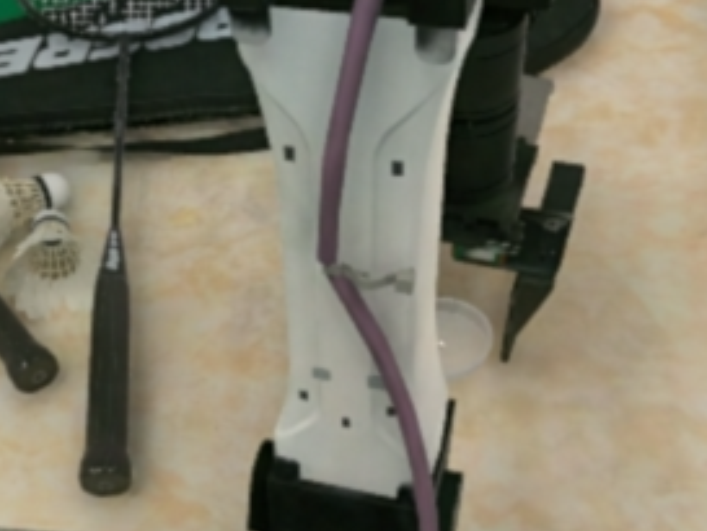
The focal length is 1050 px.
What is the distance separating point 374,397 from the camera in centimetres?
37.1

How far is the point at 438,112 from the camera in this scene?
305 millimetres

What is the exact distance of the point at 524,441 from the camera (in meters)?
0.63

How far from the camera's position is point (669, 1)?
3.125 feet

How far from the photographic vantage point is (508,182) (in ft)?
2.03

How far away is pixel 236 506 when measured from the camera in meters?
0.60

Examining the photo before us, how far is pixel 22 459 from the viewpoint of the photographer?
0.63m

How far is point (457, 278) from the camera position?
727mm

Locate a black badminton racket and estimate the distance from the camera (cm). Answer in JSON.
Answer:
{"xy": [1, 325], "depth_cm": 67.3}
